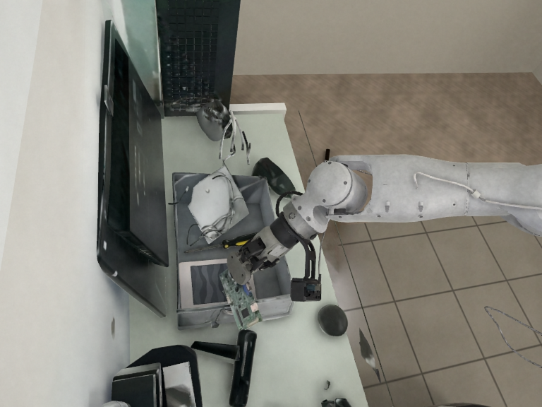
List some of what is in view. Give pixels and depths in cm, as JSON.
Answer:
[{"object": "green circuit board", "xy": [247, 313], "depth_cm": 73.8}, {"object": "black monitor", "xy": [123, 97], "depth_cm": 75.5}, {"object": "keyboard", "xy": [184, 42], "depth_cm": 96.3}, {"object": "yellow black screwdriver", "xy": [245, 237], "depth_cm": 95.8}]

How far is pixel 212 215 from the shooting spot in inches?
37.25

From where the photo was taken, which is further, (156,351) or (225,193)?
(225,193)

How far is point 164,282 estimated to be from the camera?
34.52 inches

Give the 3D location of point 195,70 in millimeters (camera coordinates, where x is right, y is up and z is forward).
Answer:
(-193, 339, 1039)

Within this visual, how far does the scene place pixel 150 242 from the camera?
71.7cm

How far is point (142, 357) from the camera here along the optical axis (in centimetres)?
67.6

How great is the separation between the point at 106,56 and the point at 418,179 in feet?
1.953

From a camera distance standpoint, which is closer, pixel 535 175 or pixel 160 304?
pixel 535 175

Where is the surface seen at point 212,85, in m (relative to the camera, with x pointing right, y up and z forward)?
(-0.156, 0.314, 1.091)

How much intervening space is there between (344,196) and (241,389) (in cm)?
42.0

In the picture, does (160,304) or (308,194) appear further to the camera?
(160,304)

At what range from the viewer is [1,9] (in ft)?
0.918

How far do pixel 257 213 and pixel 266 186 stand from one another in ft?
0.292

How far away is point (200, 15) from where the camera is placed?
91.3 cm

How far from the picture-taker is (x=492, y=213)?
0.599 m

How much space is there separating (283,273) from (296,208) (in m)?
0.263

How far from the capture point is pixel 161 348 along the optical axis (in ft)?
2.242
